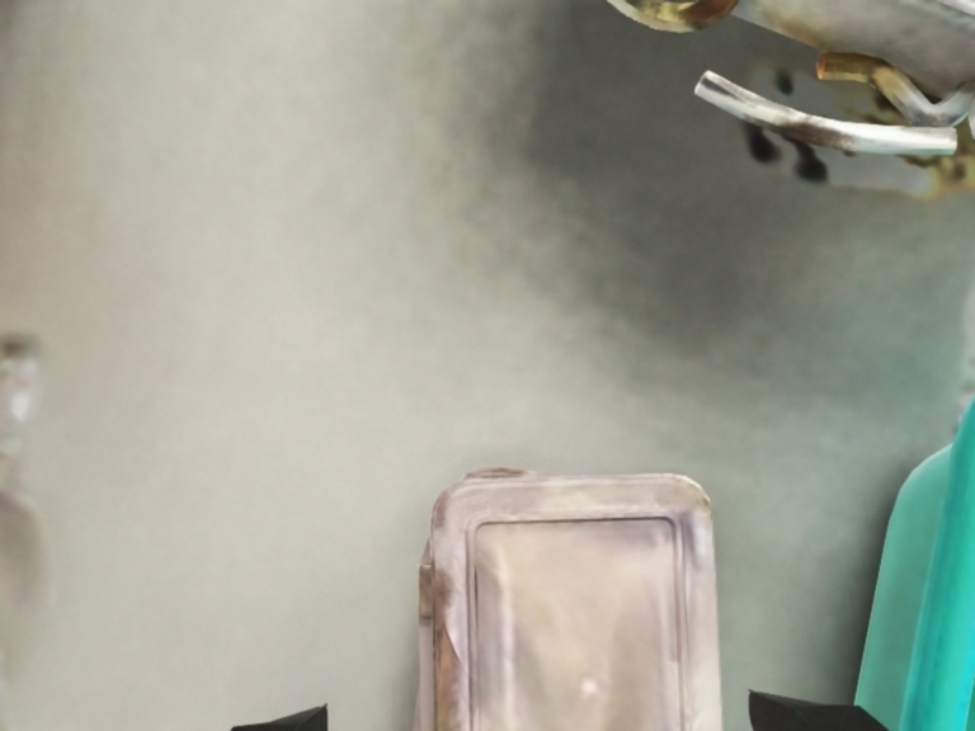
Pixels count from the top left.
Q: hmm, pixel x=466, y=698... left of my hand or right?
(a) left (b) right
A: (a) left
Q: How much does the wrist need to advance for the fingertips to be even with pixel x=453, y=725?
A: 0.3 in
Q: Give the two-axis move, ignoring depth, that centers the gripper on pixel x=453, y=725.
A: left by 0.7 in, then down by 0.3 in
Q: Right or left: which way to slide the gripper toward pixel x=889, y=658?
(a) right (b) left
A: (a) right
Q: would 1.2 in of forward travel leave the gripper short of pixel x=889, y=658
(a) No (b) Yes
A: (b) Yes
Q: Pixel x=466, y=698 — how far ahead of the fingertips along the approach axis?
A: 0.3 in
